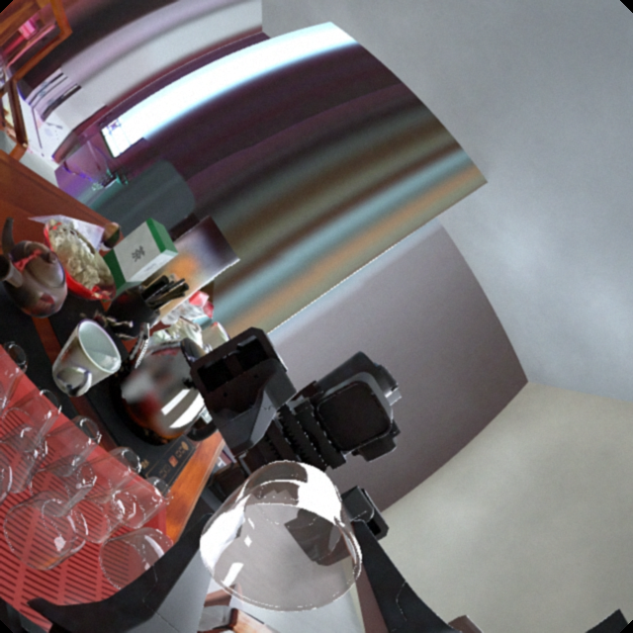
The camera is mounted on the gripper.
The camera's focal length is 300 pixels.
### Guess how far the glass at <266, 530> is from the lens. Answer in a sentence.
The range from the camera to the glass at <266, 530> is 10.8 cm.

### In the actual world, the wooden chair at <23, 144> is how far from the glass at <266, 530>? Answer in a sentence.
A straight line from the wooden chair at <23, 144> to the glass at <266, 530> would be 131.8 cm long.

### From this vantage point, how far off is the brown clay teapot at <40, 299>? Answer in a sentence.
From the viewpoint of this photo, the brown clay teapot at <40, 299> is 27.0 cm away.

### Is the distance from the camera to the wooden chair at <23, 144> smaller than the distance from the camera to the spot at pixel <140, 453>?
no

